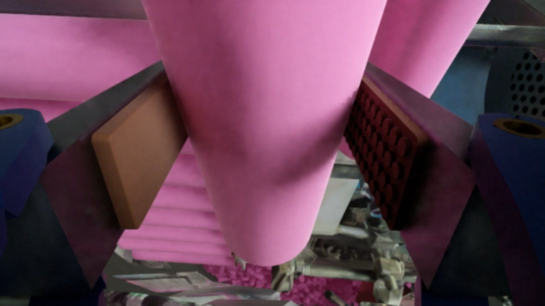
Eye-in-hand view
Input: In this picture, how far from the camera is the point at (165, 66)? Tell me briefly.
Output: That's 6.6 cm.
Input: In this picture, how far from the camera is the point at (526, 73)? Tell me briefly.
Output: That's 28.6 cm.
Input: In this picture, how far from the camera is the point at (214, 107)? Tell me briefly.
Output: That's 6.2 cm.
